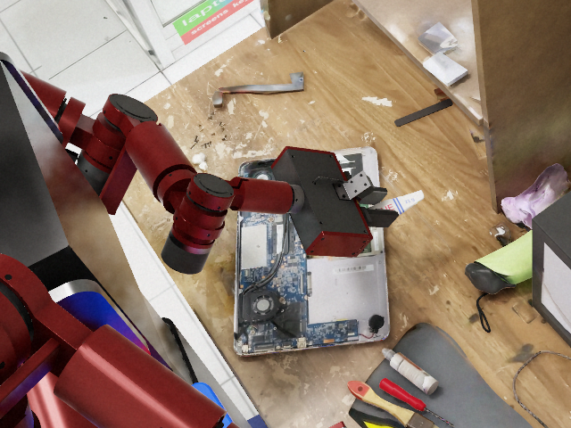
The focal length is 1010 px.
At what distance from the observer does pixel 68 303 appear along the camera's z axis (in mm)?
962

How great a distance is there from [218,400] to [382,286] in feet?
1.56

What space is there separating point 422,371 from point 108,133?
54.8 cm

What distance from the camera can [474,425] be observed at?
52.94 inches

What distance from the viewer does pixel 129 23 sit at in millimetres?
2815

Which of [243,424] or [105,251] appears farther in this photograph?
[243,424]

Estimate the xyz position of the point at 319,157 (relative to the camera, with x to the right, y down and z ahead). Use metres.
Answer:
(0.046, -0.077, 1.361)

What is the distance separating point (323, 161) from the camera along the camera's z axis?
1359 mm

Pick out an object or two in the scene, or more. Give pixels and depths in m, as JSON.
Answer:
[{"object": "dark strip", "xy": [417, 116], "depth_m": 1.638}, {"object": "white box", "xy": [451, 68], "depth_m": 1.366}, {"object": "long grey strip", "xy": [293, 88], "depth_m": 1.721}, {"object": "grey box", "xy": [436, 36], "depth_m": 1.400}, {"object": "white tube", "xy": [404, 363], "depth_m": 1.396}, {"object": "green folded umbrella", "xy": [492, 272], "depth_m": 1.419}]

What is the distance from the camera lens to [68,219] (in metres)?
1.03

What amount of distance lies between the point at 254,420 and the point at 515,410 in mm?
979

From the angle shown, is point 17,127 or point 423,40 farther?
point 423,40

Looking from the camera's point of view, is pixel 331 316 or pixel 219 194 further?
pixel 331 316

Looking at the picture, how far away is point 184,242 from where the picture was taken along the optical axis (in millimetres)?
1240

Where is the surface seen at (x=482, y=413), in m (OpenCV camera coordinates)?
(0.265, 0.268, 1.354)

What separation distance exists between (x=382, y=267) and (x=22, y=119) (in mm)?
636

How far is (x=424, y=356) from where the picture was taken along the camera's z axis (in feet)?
4.66

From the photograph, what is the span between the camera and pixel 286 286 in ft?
4.98
